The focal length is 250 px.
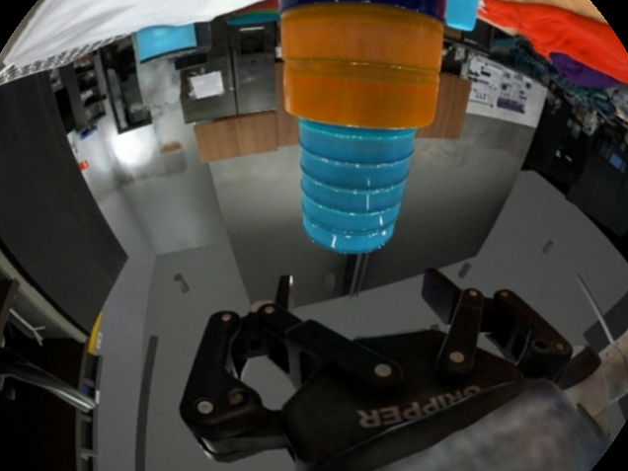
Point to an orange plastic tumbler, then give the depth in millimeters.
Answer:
(393, 110), 95 millimeters

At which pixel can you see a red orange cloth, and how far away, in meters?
(486, 10), 0.313 meters

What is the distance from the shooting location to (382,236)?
0.17 meters

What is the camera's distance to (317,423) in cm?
5.2

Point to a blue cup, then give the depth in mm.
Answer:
(352,244), 165 mm

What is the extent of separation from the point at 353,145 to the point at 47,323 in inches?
43.50

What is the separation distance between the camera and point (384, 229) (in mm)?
163

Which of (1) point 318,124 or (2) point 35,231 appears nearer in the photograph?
(1) point 318,124

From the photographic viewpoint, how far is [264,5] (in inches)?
12.73

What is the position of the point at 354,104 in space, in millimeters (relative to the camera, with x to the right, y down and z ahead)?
(17, -55, 94)

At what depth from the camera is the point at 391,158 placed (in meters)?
0.12

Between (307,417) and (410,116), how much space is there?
120 mm

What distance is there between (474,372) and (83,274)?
103.8cm

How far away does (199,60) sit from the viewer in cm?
36.1

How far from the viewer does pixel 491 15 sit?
34.6cm

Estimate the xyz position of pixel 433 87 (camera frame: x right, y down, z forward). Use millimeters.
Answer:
(57, -71, 96)

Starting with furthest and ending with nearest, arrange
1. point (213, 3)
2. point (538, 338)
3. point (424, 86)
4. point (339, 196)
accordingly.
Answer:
point (213, 3) → point (339, 196) → point (424, 86) → point (538, 338)

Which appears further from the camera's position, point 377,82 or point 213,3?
point 213,3

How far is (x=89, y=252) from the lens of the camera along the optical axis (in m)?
0.65

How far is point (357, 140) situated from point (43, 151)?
2.980 feet
